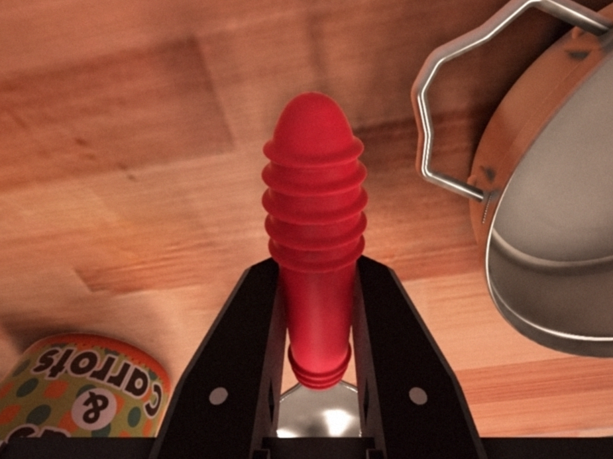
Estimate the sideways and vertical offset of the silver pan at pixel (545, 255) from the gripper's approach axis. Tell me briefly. The gripper should go 8.3cm right and 1.4cm down.
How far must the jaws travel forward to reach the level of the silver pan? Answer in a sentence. The remaining forward travel before the fingers are even with the silver pan is 3.0cm.
